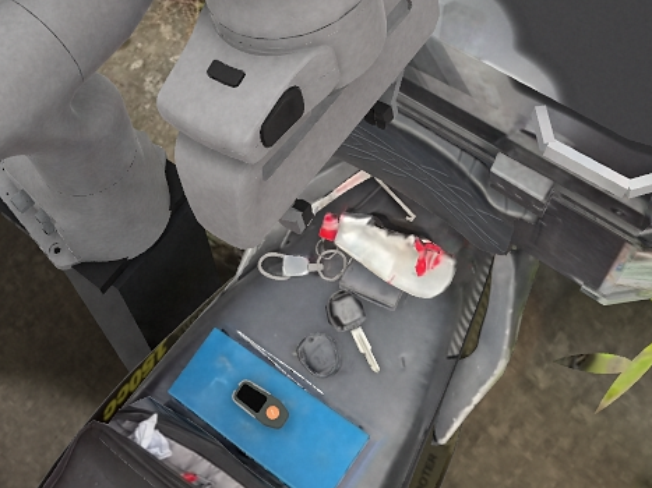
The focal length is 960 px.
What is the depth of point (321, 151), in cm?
54.3
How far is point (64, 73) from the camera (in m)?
0.804
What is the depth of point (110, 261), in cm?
108.3
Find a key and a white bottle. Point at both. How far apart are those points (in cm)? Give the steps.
Key: at (342, 301), depth ≈ 96.8 cm
White bottle: at (408, 253), depth ≈ 95.0 cm
Offset across the image ≈ 8.1 cm
Depth offset = 96.8 - 95.0 = 1.8 cm
Straight-line distance = sqrt(offset across the image^2 + depth offset^2) = sqrt(8.1^2 + 1.8^2) = 8.3 cm
